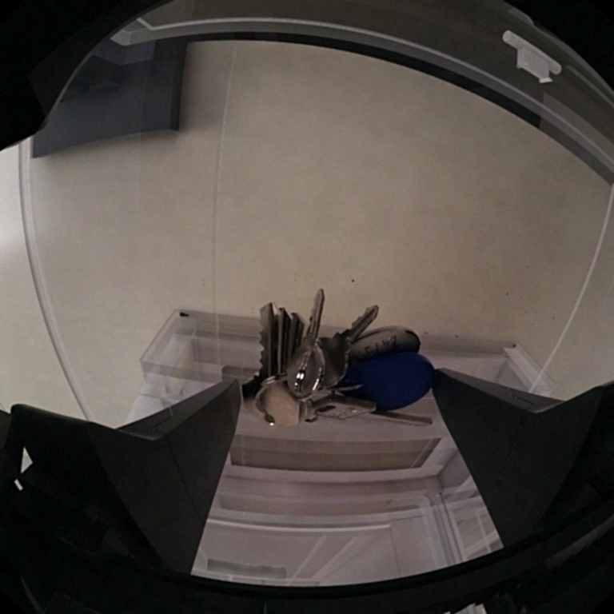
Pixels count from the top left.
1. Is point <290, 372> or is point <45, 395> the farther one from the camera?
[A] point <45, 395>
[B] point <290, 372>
[A] point <45, 395>
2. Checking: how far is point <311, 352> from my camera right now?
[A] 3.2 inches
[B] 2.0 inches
[A] 3.2 inches
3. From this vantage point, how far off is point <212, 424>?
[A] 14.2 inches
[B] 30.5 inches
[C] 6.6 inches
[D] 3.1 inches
[D] 3.1 inches
